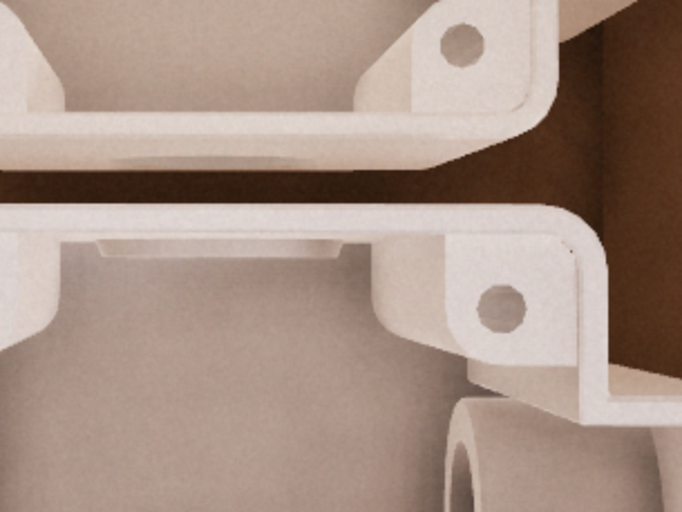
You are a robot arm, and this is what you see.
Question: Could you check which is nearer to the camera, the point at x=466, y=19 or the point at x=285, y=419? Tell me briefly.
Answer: The point at x=466, y=19, by the look of it.

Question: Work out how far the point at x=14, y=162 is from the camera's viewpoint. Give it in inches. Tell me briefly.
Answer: Somewhere near 7 inches.

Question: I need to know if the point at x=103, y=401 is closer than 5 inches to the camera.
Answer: No

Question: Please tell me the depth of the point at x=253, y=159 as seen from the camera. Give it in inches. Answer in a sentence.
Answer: The depth is 8 inches.

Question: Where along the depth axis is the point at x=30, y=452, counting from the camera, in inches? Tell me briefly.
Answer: Roughly 7 inches.

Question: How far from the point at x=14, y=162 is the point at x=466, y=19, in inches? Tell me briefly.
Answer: Best guess: 2 inches.

